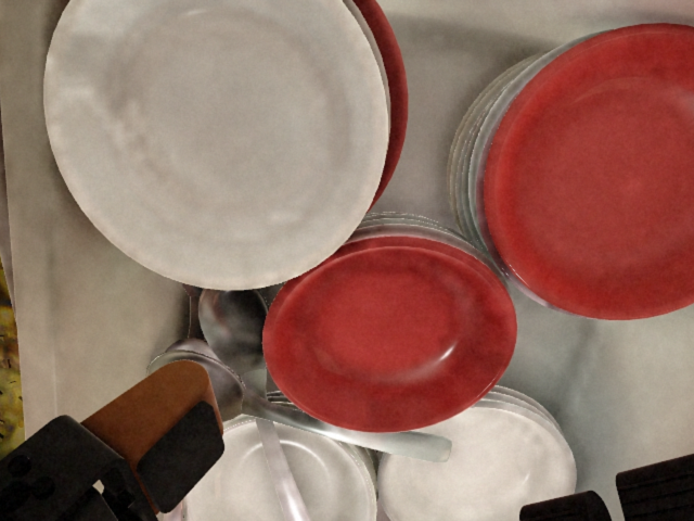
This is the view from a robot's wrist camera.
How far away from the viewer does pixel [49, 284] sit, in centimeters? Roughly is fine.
16 cm.
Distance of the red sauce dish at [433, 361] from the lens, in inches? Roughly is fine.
8 in.
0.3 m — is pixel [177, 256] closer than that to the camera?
Yep.
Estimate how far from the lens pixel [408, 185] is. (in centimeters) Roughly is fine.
23 cm.
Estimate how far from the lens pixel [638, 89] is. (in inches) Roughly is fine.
7 in.
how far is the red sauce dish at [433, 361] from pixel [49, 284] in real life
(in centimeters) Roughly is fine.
14 cm.
